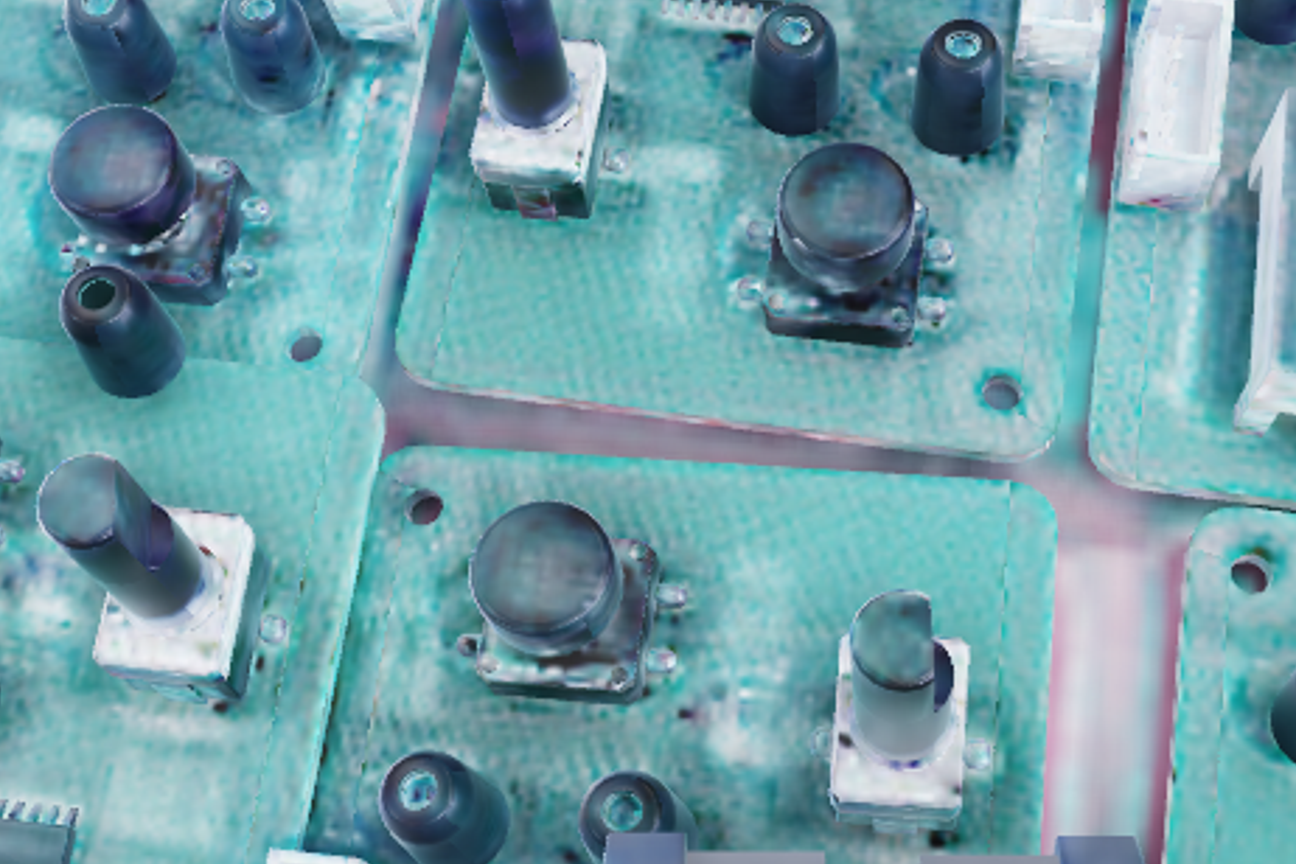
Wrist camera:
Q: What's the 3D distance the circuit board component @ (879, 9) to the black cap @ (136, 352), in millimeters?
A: About 64 mm, straight-line.
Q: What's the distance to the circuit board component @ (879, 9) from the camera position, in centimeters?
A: The circuit board component @ (879, 9) sits about 14.7 cm away.
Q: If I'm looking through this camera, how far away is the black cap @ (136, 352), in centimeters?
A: 13.0 cm.
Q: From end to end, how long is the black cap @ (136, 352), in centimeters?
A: Around 1.1 cm long.
